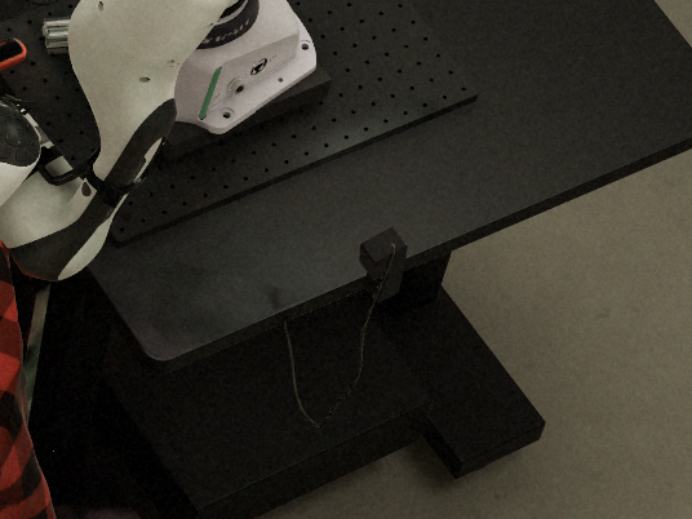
> Tell me the distance from the camera to the spot at (196, 26). Reply in plain English.
By my estimate, the spot at (196, 26) is 3.88 m from the camera.
> Given the spot at (344, 372) and the spot at (155, 350), return the one closer to the camera. Reply in plain English.
The nearer to the camera, of the spot at (344, 372) and the spot at (155, 350), is the spot at (155, 350).
> Guess how far the spot at (94, 435) is from the lens. Reply in plain English.
The depth of the spot at (94, 435) is 5.09 m.
